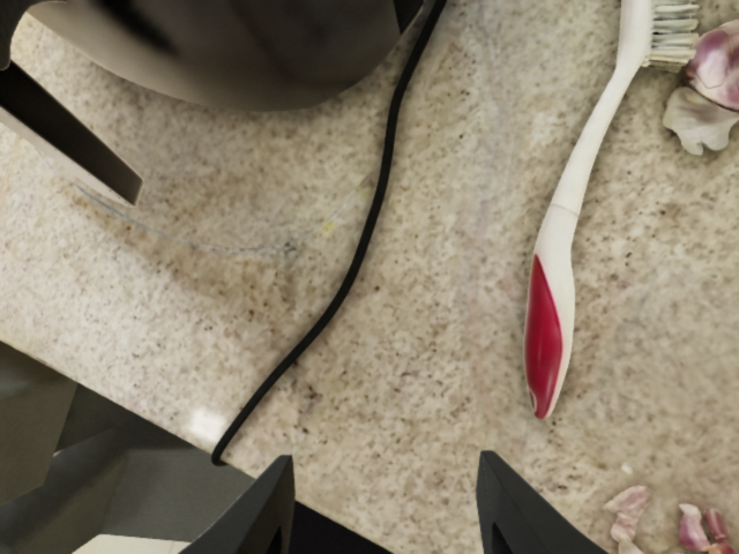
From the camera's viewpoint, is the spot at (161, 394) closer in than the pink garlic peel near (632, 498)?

No

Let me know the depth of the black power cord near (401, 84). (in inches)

10.2

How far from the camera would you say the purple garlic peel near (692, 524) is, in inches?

9.1

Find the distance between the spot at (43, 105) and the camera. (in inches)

7.8

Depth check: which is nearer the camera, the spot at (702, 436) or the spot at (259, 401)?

spot at (702, 436)

